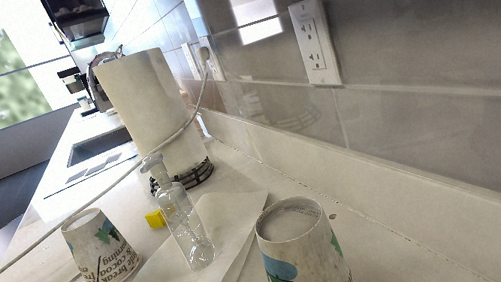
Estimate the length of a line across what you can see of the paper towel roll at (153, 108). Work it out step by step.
Physical size ≈ 19.4 cm
Endpoints: (124, 56), (169, 137)
Apparent size = √((169 - 124)² + (137 - 56)²) = 93 px
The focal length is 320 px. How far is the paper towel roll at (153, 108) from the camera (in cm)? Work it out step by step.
Depth = focal length · physical size / apparent size = 320 · 19.4 / 93 = 66.8 cm
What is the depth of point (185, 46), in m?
0.928
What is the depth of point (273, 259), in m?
0.247
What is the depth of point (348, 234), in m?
0.466
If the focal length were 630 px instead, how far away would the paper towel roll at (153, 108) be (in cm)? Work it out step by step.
Depth = focal length · physical size / apparent size = 630 · 19.4 / 93 = 131.4 cm
